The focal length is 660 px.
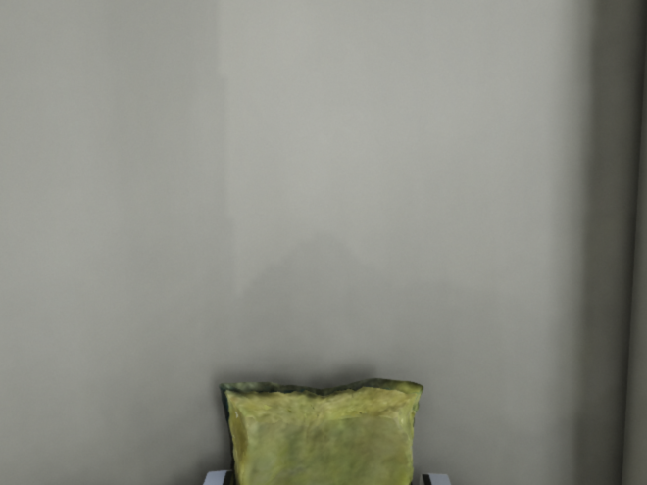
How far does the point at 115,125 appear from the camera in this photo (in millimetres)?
186

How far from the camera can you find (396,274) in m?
0.195

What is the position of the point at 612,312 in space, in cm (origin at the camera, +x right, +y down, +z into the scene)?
(8.6, 2.1, 19.8)

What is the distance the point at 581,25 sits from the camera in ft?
0.607

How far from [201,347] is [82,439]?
4.7 centimetres

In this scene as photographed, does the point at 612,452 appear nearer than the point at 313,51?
No

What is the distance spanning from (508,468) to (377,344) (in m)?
0.058

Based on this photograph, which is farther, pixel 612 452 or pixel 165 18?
pixel 612 452

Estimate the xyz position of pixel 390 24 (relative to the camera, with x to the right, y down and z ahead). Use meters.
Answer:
(0.018, -0.060, 0.184)

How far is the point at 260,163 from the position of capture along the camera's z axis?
7.43 inches

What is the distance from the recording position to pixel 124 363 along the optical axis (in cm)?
19.7

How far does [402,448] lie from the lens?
15.2 cm

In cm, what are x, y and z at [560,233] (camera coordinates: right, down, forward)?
(6.9, -0.3, 19.4)

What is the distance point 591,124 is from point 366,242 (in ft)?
0.236

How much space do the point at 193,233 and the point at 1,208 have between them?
55 mm

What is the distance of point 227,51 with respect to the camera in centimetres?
18.4

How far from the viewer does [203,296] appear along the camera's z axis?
19.4 cm

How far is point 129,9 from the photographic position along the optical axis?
18.2 cm

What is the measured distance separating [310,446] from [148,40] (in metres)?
0.116

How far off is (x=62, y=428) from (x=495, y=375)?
0.133 m
